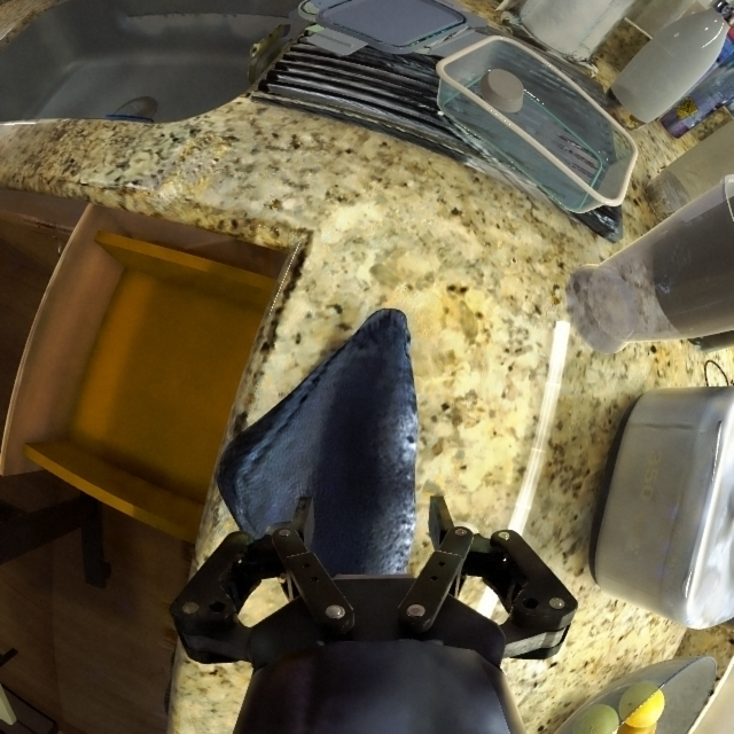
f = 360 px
The offset in depth of pixel 26,247 relative to the small beige oval block at 500,84 is 35.3 cm.
The estimated depth of the whitish bottle at 632,93 from the camera is 30.0 cm.
Of pixel 390,358 and the clear food container at 546,94, the camera is closer to pixel 390,358.
Out of pixel 681,592 and pixel 101,63, the one further from the camera is pixel 101,63.
The estimated depth of pixel 75,594 from the camera is 89.2 cm.
In this image, the depth of pixel 358,369 is roughly 23.3 cm.
Measured in 3D, the distance from the small beige oval block at 500,84 to pixel 671,599 is 48.3 cm.
